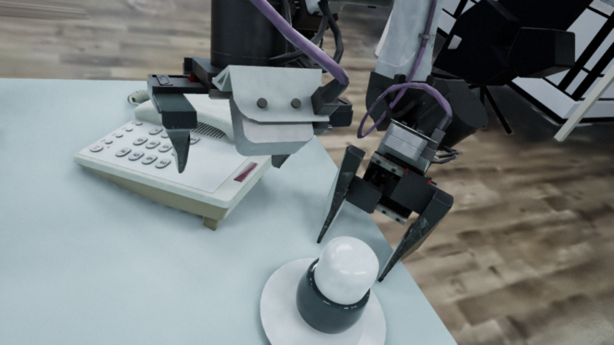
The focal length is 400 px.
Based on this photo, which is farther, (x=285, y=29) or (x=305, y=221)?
(x=305, y=221)

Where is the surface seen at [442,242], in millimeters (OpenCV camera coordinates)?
(570, 293, 1691)

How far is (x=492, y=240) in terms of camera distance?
1.790 metres

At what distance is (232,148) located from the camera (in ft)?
1.614

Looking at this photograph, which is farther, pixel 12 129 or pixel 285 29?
pixel 12 129

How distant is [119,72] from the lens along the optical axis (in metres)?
1.975

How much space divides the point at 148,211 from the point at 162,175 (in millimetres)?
52

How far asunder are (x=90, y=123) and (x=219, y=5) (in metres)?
0.364

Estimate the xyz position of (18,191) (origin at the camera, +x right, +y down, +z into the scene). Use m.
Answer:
(-0.311, 0.021, 0.435)

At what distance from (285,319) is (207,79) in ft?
0.832

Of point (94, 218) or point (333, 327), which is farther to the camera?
point (94, 218)

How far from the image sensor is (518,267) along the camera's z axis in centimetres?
170.3

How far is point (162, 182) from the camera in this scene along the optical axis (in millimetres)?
432

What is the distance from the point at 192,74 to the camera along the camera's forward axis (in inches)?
12.71

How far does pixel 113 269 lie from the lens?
0.398 metres

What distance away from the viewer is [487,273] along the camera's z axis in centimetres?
162.4

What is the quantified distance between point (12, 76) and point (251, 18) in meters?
1.938
